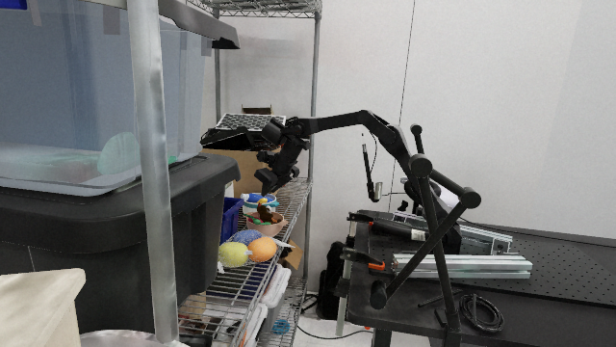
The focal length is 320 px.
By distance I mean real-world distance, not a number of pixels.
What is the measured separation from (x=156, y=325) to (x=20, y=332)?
0.224 meters

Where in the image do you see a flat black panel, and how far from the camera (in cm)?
[243,144], 127.4 cm

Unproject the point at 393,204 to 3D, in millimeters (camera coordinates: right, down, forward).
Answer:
(472, 173, 1794)

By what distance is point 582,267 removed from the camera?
84.3cm

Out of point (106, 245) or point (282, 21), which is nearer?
point (106, 245)

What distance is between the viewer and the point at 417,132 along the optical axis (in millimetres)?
1098

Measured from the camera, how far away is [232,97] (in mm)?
1742

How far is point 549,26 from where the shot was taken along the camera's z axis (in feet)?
4.947

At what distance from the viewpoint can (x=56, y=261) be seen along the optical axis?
1.413 ft

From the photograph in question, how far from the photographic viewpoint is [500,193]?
171.8 centimetres

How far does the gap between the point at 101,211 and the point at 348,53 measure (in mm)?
1453

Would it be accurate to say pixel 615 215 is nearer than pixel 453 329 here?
No

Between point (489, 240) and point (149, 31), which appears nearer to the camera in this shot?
point (149, 31)

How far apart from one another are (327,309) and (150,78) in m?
1.635

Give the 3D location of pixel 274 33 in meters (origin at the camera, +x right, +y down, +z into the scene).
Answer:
(-0.168, -0.710, 1.640)

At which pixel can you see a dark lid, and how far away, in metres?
[179, 14], 0.479 metres

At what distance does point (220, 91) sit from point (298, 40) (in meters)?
0.492

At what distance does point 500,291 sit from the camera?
2.388 feet

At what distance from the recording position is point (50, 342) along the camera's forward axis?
0.197m
